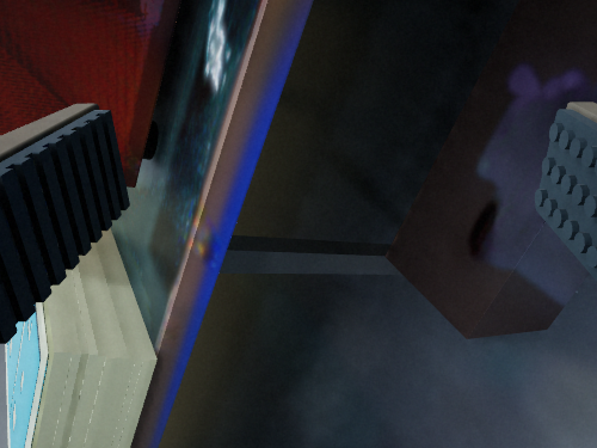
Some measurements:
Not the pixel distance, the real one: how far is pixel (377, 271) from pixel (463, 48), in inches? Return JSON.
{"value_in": 19.9}

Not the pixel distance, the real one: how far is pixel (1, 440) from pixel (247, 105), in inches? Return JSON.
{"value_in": 42.3}

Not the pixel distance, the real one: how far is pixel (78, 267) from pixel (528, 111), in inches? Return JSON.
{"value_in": 22.5}

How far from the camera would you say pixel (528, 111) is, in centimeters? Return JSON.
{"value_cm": 62.1}

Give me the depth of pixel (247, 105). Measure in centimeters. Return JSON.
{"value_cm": 20.9}

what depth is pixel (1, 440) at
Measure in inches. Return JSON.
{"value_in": 38.2}

